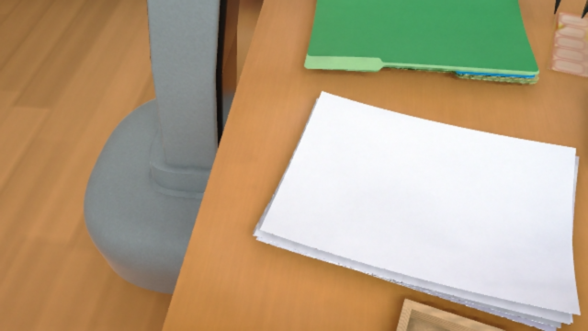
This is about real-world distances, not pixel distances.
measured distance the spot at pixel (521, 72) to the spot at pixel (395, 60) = 160 mm.
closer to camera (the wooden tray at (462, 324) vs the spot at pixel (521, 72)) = The wooden tray at (462, 324).
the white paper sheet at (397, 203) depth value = 568 mm.
